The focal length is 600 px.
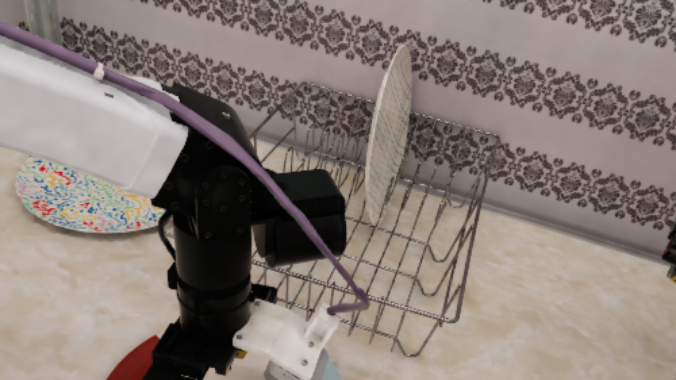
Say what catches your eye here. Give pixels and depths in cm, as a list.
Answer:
- metal wire dish rack (449,321): 57.5 cm

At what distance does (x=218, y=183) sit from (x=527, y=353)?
50.7 cm

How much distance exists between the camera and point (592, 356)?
0.735 m

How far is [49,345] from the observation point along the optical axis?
24.77 inches

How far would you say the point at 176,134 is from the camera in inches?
13.92

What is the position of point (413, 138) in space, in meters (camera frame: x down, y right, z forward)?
(-0.082, 0.121, 0.968)

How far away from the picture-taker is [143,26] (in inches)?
40.82

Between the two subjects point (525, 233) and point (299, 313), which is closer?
point (299, 313)

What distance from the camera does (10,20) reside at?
1017mm

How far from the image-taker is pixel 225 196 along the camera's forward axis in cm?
38.3

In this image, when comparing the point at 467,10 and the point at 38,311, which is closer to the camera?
the point at 38,311

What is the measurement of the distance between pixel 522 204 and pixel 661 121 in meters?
0.239

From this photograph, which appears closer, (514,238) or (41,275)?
(41,275)

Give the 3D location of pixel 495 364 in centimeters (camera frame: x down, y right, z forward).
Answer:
(20.7, 18.7, 70.0)

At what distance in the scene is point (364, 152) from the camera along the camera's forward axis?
3.378 ft

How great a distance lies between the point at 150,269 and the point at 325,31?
0.453 metres

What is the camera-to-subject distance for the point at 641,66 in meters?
0.832

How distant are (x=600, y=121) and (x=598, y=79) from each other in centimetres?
6.5
